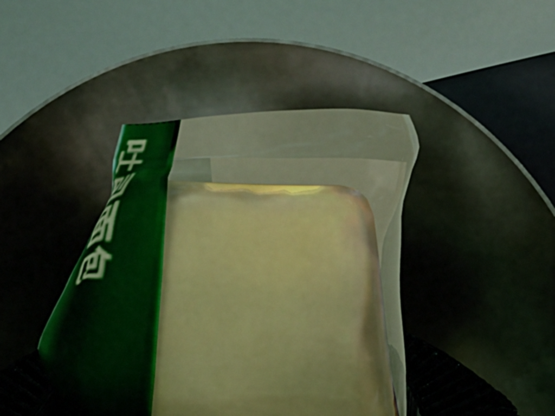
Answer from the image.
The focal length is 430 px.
(1) fingers to the point at (430, 85) how far
Use a full sentence.
Solution: The point at (430, 85) is located 27.3cm from the end effector's fingertips.
(2) Compute the lateral displacement of the point at (382, 104) from the center of the fingertips. Use a full sentence.
Solution: The left/right gap between the gripper fingers and the point at (382, 104) measures 6.7cm to the right.
(3) Lateral offset direction of the point at (481, 88) relative to the TCP: left or right? Use a full sentence.
Solution: Relative to the end effector, the point at (481, 88) falls on the right.
